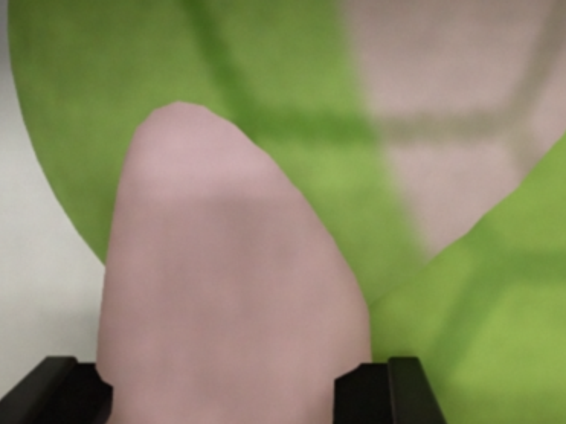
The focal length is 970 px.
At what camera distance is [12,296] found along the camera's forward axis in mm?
251

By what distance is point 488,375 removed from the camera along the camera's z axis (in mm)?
141

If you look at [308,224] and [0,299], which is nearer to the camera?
[308,224]

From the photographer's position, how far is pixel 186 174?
0.454 feet

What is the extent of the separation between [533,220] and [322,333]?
0.035 meters

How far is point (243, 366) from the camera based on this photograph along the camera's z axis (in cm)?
12.9

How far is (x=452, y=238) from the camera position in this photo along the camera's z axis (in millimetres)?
140

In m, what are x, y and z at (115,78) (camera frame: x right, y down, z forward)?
(-0.026, -0.020, 0.150)

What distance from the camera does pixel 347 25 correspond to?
5.39 inches

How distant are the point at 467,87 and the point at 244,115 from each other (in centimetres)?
3.2

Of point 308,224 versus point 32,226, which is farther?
point 32,226

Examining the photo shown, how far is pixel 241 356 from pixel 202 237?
0.056ft

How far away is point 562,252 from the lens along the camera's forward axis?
0.455 ft

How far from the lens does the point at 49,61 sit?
0.161m

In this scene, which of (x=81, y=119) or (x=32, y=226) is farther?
(x=32, y=226)

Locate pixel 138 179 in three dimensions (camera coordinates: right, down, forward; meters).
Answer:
(-0.021, -0.005, 0.142)

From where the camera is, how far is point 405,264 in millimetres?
141

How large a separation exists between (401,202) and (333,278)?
0.015 m

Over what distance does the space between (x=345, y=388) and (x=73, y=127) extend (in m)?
0.062

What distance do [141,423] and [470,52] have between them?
68 mm

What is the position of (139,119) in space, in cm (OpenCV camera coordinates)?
(-2.2, -1.4, 14.8)
